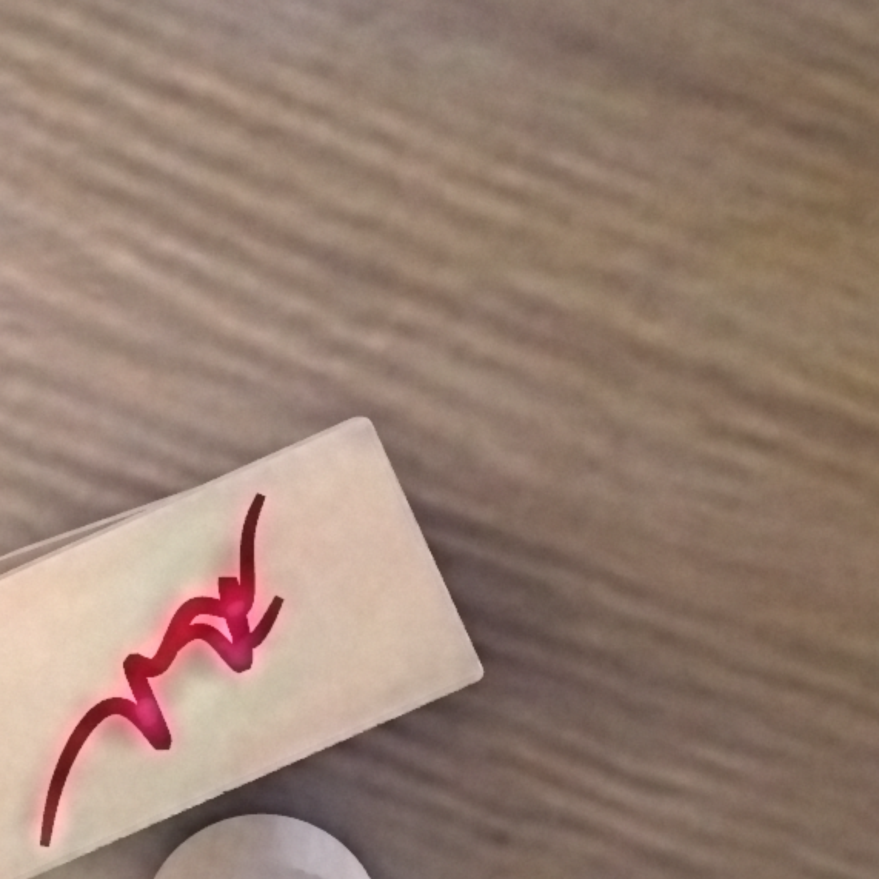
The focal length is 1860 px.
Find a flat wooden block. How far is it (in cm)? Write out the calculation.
Position in the image: (46, 713)
Edge pixels: (85, 537), (203, 802)
Apparent size = √((203 - 85)² + (802 - 537)²) = 290 px
Real size ≈ 2.8 cm
Distance = focal length × real size / apparent size = 1860 × 2.8 / 290 = 18.0 cm
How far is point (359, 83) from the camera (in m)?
0.226
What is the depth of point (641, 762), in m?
0.228
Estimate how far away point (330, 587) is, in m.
0.181
